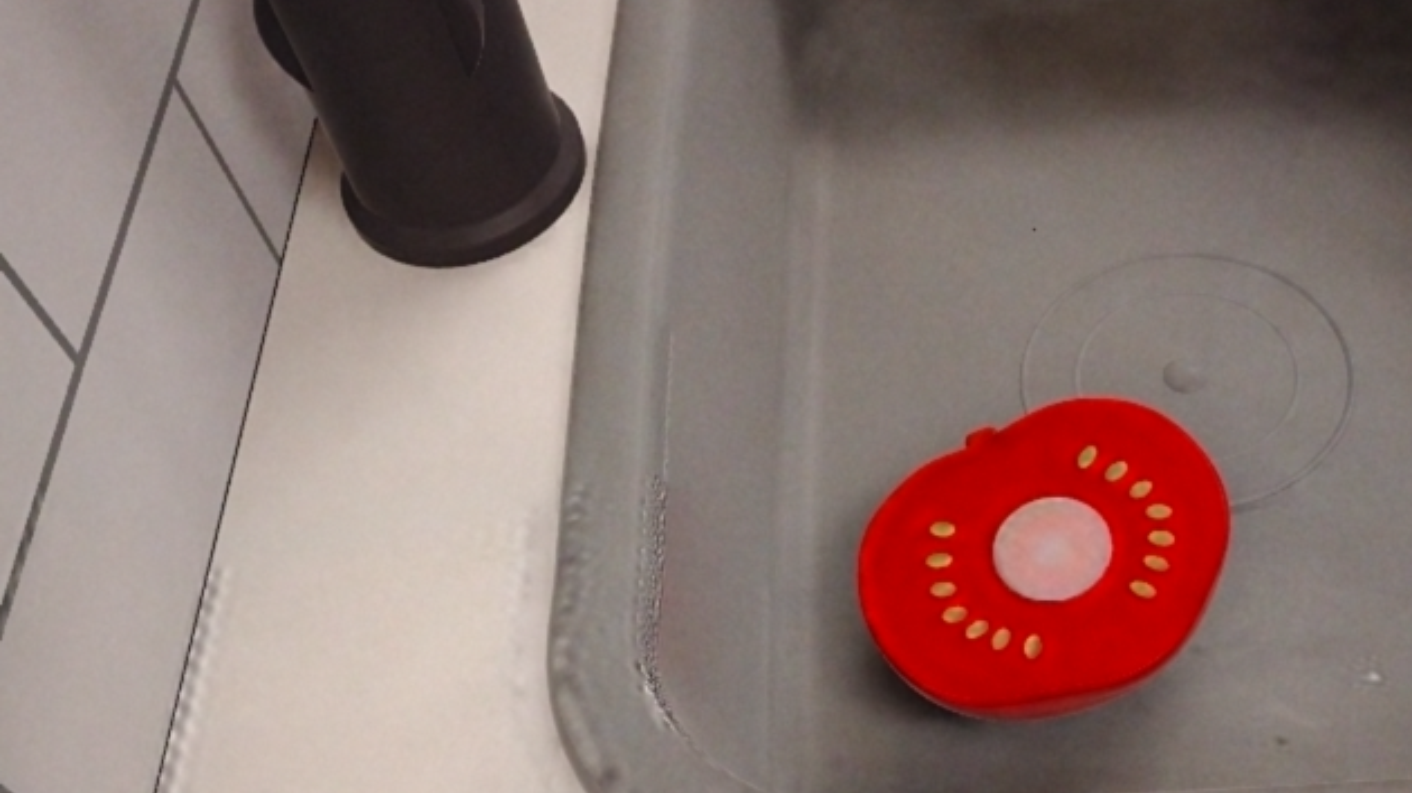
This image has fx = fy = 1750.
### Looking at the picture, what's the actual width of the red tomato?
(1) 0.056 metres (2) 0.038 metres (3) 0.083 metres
1

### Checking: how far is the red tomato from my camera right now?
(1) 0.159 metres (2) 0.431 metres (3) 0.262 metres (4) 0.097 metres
3

